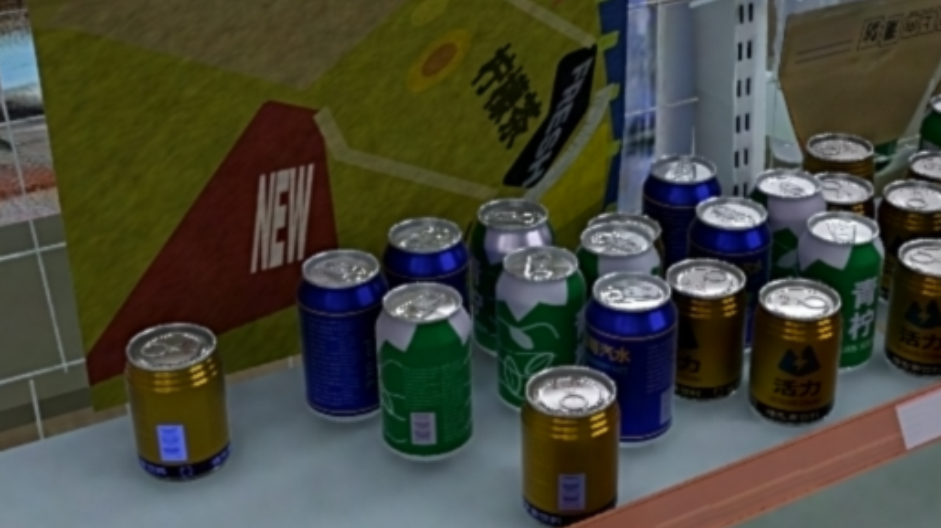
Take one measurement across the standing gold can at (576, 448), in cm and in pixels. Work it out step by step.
True size ≈ 6.4 cm
Opposite edges: (520, 448), (618, 448)
Size in pixels = 618 - 520 = 98 px
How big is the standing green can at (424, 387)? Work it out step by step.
True size ≈ 12.4 cm
Opposite edges: (422, 283), (427, 459)
Size in pixels = √((427 - 422)² + (459 - 283)²) = 176 px
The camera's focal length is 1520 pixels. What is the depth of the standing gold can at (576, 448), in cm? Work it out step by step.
Depth = focal length · true size / size in pixels = 1520 · 6.4 / 98 = 99.3 cm
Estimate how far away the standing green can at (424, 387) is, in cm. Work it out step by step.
Depth = focal length · true size / size in pixels = 1520 · 12.4 / 176 = 107.1 cm
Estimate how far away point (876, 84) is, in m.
1.408
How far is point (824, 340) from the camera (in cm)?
108.5
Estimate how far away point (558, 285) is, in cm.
107.7
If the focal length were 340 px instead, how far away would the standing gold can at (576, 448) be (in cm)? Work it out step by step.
Depth = focal length · true size / size in pixels = 340 · 6.4 / 98 = 22.2 cm
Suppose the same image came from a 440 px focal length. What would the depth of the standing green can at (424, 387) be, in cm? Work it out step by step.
Depth = focal length · true size / size in pixels = 440 · 12.4 / 176 = 31.0 cm
